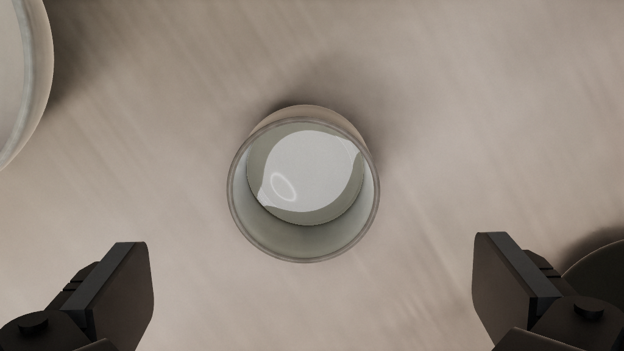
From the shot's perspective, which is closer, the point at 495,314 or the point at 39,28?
the point at 495,314

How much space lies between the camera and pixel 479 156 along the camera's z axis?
0.24 metres

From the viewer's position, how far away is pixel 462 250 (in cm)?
25.6

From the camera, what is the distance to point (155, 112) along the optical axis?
0.792 feet

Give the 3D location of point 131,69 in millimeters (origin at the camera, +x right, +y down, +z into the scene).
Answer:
(-77, -45, 237)

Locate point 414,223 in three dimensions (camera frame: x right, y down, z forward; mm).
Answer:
(46, 22, 253)

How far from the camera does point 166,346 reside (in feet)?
0.89

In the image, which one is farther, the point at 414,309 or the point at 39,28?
the point at 414,309

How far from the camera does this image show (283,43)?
0.766 feet

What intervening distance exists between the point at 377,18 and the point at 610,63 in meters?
0.10

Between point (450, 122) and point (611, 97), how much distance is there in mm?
69

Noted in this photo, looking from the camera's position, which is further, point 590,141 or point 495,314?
point 590,141

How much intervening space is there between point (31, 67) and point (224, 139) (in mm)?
86

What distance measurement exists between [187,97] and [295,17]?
58 mm

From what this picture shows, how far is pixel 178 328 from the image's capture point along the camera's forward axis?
0.27 m

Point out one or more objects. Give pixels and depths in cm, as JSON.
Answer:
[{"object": "small cup", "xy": [289, 164], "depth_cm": 23.6}]

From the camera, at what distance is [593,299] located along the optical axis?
0.10m

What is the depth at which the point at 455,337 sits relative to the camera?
268mm
